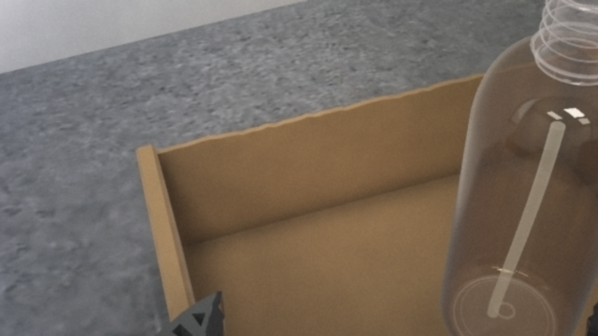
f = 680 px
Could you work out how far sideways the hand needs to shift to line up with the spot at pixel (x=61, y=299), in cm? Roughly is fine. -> left 7 centimetres
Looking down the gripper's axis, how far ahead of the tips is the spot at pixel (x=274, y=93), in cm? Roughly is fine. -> 18 centimetres
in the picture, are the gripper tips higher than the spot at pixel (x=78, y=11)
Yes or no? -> no
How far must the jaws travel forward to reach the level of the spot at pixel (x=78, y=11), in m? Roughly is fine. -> 0.21 metres
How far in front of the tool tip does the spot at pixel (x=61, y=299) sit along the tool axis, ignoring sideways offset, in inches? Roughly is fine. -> 3 inches
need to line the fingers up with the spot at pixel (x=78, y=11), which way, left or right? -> left
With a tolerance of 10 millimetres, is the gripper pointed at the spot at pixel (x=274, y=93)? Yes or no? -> no
